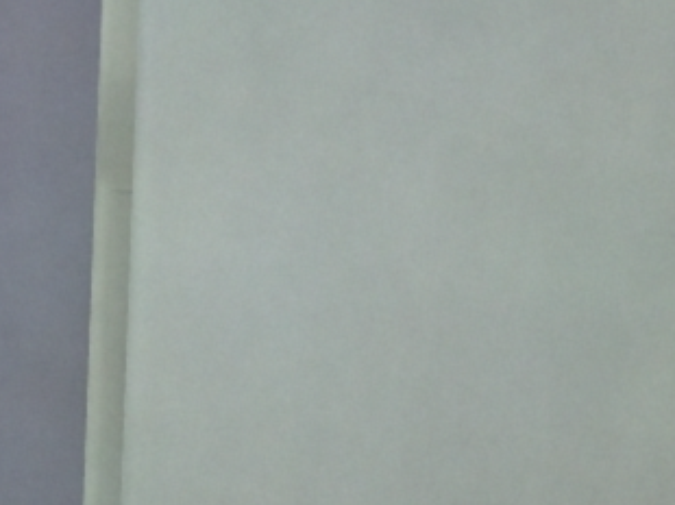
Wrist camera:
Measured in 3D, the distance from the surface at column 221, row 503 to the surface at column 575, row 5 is 2 inches.
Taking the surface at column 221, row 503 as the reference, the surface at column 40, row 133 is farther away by 4 inches.
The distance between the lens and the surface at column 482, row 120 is 7 inches.
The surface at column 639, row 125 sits 6 inches from the camera.
